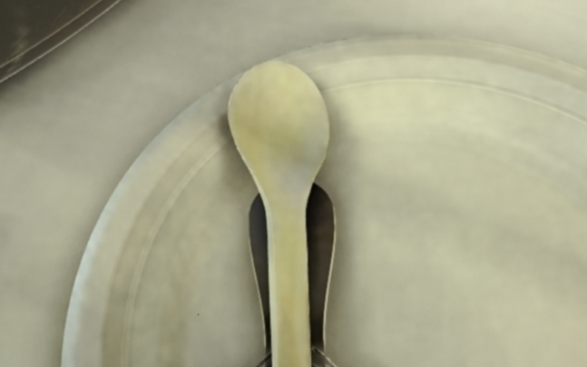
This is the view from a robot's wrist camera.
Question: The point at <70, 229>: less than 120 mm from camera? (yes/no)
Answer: No

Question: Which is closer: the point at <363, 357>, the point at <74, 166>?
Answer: The point at <363, 357>

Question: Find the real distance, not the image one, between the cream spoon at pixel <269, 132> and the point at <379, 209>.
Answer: Approximately 48 mm

